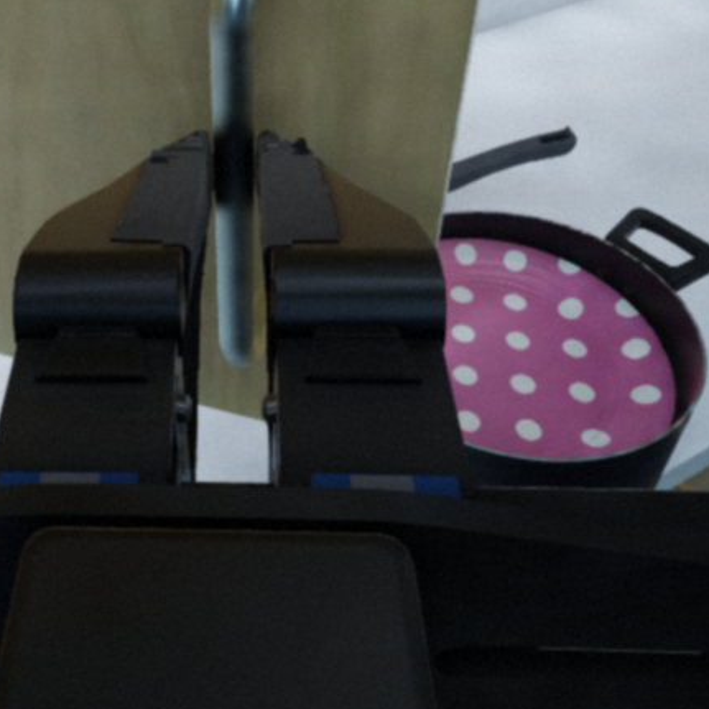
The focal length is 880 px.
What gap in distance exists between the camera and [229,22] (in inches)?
5.54

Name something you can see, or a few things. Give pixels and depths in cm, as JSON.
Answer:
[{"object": "pot", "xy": [662, 285], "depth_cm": 67.6}, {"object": "blue-grey flat pan", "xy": [540, 143], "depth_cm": 85.4}]

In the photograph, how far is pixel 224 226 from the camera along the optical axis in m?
0.172

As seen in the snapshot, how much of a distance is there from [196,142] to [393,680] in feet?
0.381

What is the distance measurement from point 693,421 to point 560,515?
697 mm

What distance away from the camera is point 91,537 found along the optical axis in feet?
0.205

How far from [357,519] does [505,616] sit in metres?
0.018

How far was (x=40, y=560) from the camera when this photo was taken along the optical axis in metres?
0.061

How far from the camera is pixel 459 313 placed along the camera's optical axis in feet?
2.286

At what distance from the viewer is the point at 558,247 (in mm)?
728

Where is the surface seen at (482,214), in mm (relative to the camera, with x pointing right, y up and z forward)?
(97, 114, 720)

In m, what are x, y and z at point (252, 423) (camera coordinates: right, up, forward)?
(-0.081, -0.050, 0.683)

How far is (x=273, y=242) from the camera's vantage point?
9.7 cm

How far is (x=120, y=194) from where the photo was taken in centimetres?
11.9
